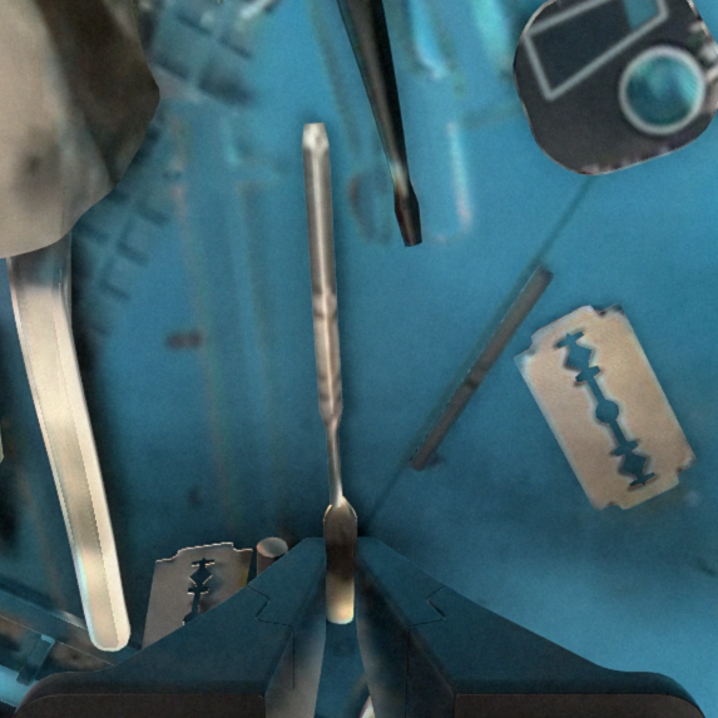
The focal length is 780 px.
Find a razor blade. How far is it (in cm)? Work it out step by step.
Pixel: (559, 386)
Opposite edges: (553, 434), (658, 382)
Apparent size = sqrt((658 - 553)**2 + (434 - 382)**2) = 117 px
True size ~ 2.2 cm
Depth = focal length * true size / apparent size = 780 * 2.2 / 117 = 14.7 cm
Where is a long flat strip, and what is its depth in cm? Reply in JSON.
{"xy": [67, 415], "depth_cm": 14.3}
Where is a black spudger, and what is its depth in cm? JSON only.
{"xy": [371, 44], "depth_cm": 12.8}
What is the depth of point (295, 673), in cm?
10.9
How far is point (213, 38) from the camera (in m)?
0.132
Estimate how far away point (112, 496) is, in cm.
15.8
